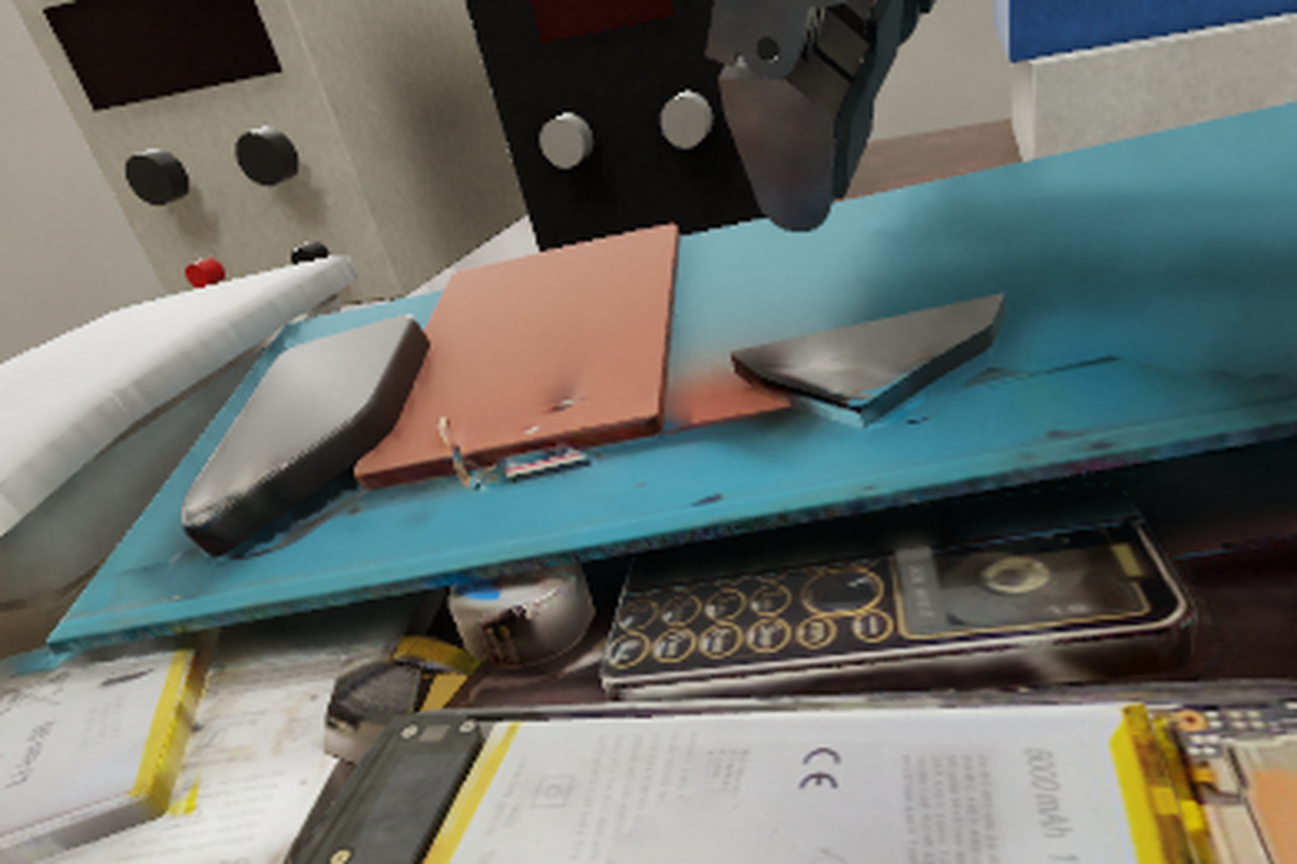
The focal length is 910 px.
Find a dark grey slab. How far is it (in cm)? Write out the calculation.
Pixel: (349, 415)
Edge pixels: (182, 504), (423, 334)
Size in the image = sqrt((423 - 182)^2 + (504 - 334)^2) = 295 px
True size ≈ 6.5 cm
Distance from the camera = focal length * true size / size in the image = 910 * 6.5 / 295 = 20.1 cm
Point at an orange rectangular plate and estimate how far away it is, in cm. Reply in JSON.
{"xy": [587, 312], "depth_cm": 22.0}
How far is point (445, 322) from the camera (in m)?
0.233
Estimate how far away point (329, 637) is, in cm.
18.0
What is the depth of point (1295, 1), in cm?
34.3
